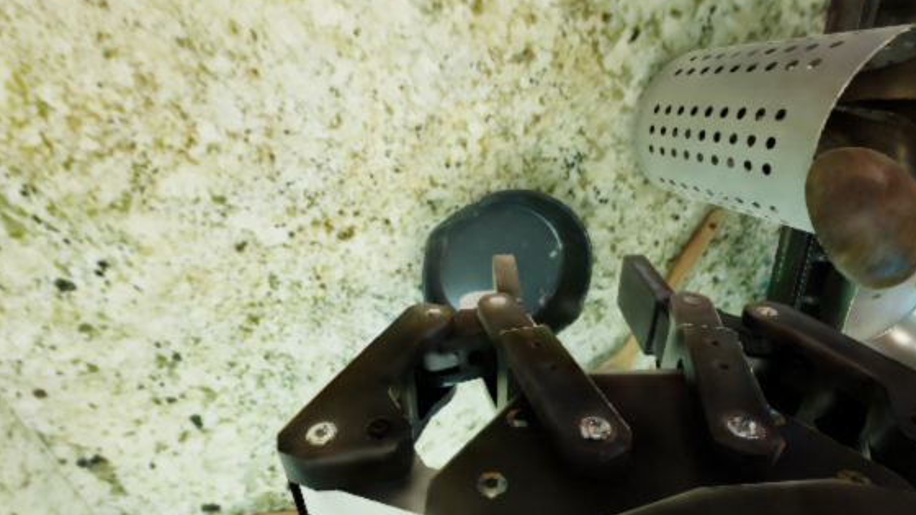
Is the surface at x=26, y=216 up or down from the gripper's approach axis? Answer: down
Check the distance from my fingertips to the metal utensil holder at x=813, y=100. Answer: 197 mm
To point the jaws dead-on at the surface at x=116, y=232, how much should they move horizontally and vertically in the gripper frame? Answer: left 295 mm, down 33 mm
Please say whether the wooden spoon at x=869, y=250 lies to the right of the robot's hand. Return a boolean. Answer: true
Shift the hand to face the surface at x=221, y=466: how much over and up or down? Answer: left 285 mm, down 262 mm
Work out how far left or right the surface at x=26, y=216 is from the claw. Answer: left 340 mm
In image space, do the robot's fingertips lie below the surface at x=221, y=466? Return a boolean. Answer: false
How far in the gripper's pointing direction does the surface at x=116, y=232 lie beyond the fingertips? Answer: 155 mm
